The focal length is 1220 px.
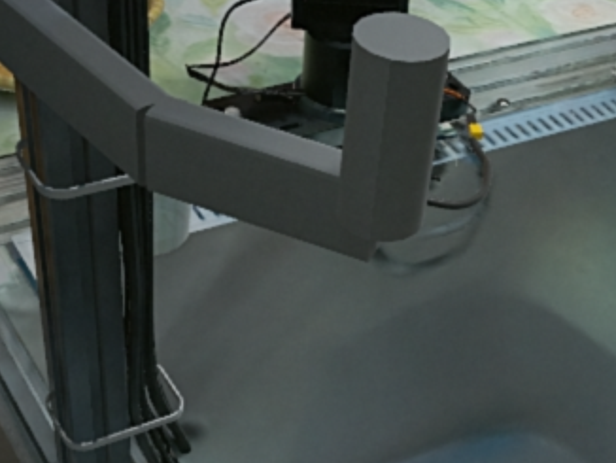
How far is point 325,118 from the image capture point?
89.8 cm

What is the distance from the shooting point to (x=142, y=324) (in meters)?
0.565

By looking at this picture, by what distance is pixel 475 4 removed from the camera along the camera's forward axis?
3.629 ft

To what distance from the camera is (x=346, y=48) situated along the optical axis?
0.870 metres

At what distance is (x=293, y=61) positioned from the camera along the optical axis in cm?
100.2

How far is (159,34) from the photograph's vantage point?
101.8 cm

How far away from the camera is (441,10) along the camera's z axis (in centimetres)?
109.2

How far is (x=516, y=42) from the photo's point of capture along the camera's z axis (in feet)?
3.467

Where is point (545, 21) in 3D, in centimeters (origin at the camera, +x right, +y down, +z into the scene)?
(21.2, -18.7, 109.2)

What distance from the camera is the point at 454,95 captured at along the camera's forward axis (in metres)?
0.938
